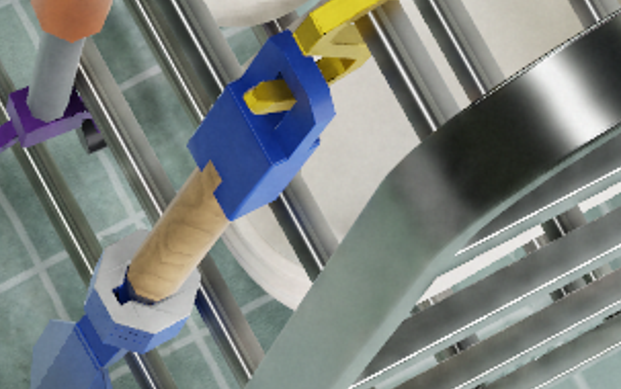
Prompt: Determine whether the metal shoe rack seen at (x=451, y=189) is positioned at a distance of less than 1 m from the camera.
Response: yes

Prompt: When you look at this photo, can you tell me which of the two, the shoehorn blade seen at (x=62, y=351) or the hook seen at (x=337, y=46), is positioned farther away from the camera that took it?
Response: the shoehorn blade

Prompt: Where along the depth axis is the point at (x=429, y=9), counting from the camera?
Response: 0.967 m

Prompt: How far apart are the point at (x=488, y=3) and the hook seen at (x=337, y=46) in real space, point to point?
Response: 0.280 m

Prompt: Checking: how far is the metal shoe rack seen at (x=451, y=189) from the shoehorn blade seen at (x=62, y=351)?
Response: 0.434 m

